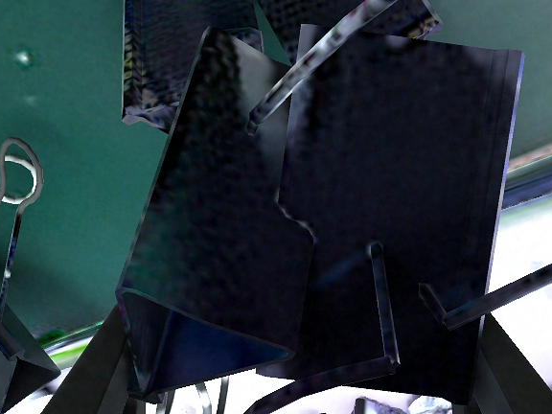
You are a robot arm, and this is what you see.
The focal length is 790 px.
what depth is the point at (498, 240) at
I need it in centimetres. 25.5
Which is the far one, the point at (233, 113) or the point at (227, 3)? point at (227, 3)
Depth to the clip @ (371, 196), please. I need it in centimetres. 11.4
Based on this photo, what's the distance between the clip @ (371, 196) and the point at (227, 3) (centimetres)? 9.4
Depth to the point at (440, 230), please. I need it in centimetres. 11.4
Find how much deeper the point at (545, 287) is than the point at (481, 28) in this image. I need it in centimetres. 5.1
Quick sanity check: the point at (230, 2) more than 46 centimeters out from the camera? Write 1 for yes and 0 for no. 0
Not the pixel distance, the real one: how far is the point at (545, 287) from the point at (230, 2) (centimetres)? 15.1
